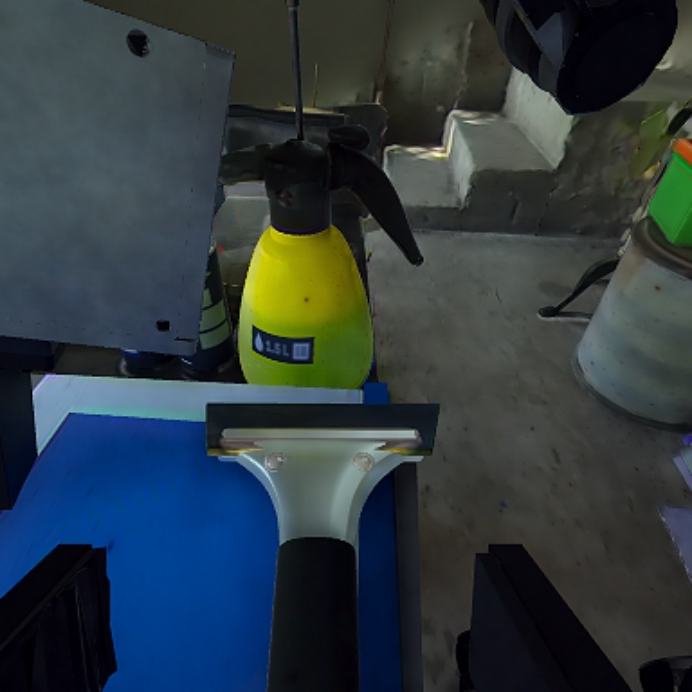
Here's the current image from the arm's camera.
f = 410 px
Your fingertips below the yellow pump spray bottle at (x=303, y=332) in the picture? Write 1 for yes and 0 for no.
1.
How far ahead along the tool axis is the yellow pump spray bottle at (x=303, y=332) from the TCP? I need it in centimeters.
Approximately 27.9 centimeters.
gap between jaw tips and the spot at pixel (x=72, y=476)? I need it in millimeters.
The spot at pixel (x=72, y=476) is 157 millimeters away.
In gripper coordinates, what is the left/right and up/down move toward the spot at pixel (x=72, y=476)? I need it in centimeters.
You'd move 11.2 centimeters left and 2.6 centimeters down.
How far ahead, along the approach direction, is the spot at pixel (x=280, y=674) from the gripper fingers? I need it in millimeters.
About 20 millimeters, forward only.
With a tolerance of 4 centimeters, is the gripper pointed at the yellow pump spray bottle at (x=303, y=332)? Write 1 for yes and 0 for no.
1
